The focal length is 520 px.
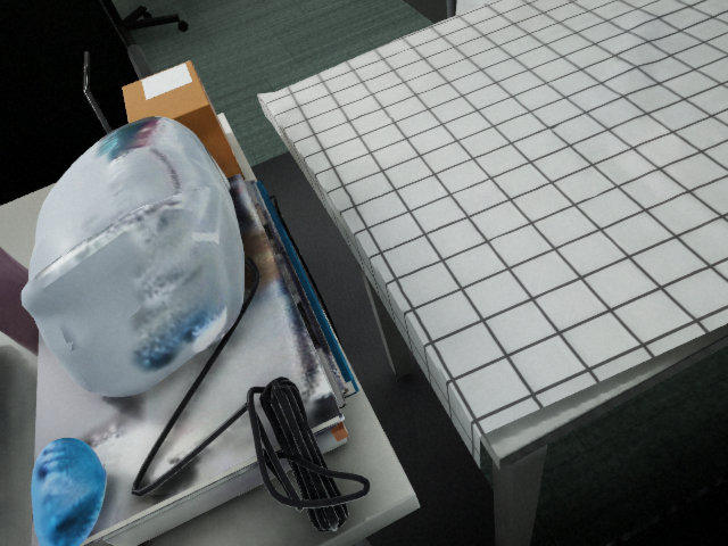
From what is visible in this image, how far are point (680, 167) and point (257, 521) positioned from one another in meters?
0.499

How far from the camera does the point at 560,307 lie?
1.449ft

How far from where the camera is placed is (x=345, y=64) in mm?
777

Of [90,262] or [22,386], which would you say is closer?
[90,262]

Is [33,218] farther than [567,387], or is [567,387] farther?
[33,218]

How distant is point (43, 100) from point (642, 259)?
1.191 metres

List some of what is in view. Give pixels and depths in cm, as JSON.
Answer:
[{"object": "thin book", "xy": [267, 216], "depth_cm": 50.2}, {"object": "black bundled cable", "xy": [323, 505], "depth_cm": 31.4}, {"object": "white plastic bag", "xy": [142, 308], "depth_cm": 33.4}]

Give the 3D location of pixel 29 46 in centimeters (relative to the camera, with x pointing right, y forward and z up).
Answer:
(-66.7, 104.2, 45.2)

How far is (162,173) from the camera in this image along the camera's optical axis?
0.381 meters

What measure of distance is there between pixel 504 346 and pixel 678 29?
52.5cm

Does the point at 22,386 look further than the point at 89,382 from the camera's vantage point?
Yes

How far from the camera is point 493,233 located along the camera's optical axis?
1.670 feet

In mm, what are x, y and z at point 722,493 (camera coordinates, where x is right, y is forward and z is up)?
(674, 984, -414)

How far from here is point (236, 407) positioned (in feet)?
1.180

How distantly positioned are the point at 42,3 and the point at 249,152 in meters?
1.026

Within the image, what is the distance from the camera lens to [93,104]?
0.701 m

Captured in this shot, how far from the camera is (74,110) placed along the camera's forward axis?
3.785 feet

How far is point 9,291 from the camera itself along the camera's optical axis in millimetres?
456
